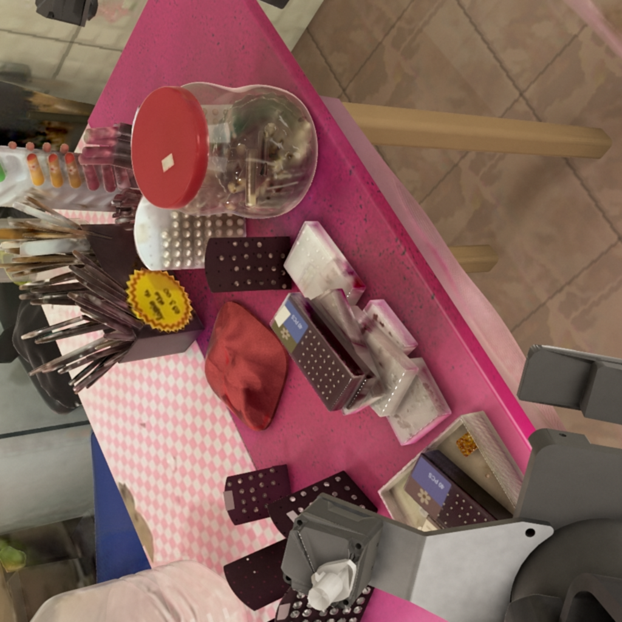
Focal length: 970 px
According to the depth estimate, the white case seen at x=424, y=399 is 36 inches from the camera.
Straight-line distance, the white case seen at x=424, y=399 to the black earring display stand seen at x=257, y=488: 10 inches.
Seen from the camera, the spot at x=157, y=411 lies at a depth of 51 inches.
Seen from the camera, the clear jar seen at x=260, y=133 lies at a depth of 38 inches.
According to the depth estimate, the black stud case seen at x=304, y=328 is 36 inches from the camera.
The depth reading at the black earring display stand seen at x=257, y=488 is 42 inches.
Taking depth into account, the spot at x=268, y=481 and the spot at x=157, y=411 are 11 inches apart.
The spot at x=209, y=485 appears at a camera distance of 48 inches.
